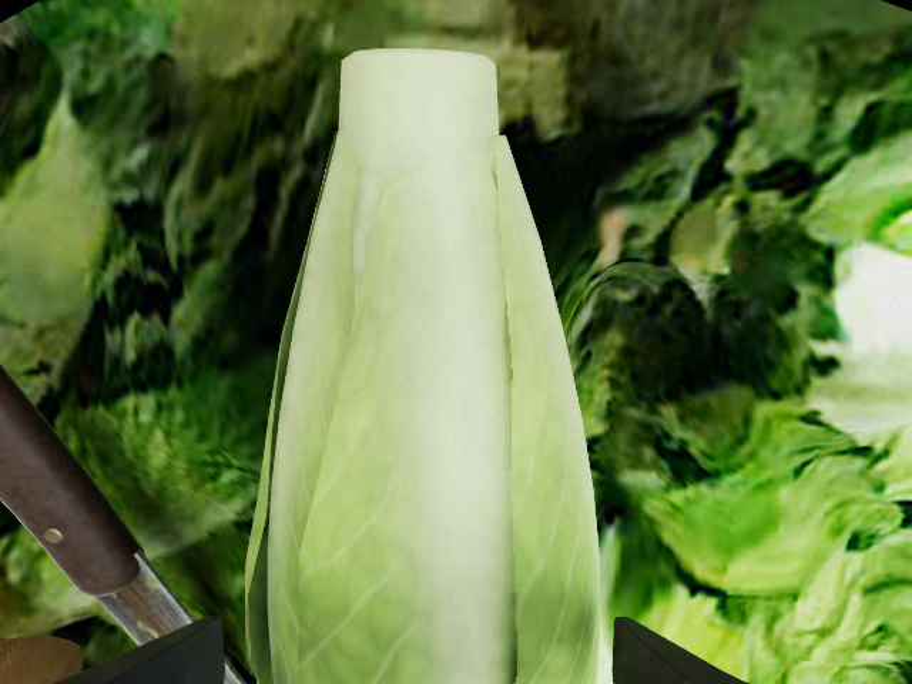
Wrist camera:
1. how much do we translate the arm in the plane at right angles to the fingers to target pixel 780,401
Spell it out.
One hundred thirteen millimetres right; thirty-one millimetres up
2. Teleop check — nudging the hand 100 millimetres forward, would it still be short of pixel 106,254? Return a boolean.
False
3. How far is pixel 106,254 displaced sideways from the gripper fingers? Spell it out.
Ninety-nine millimetres left
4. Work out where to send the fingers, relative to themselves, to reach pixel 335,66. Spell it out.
Twenty-seven millimetres left; one hundred thirty-one millimetres up; sixty-eight millimetres forward
